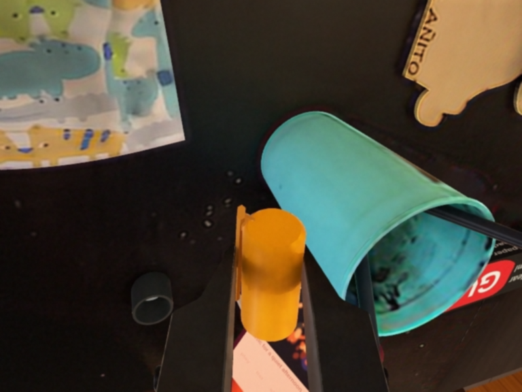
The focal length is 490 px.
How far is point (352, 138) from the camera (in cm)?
23.9
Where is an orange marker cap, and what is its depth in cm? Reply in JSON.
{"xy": [264, 260], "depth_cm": 12.2}
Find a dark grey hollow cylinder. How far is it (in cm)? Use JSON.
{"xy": [154, 308], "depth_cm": 29.5}
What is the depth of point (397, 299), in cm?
25.0
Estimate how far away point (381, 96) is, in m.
0.282
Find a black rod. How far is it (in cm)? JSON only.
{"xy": [481, 225], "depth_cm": 20.7}
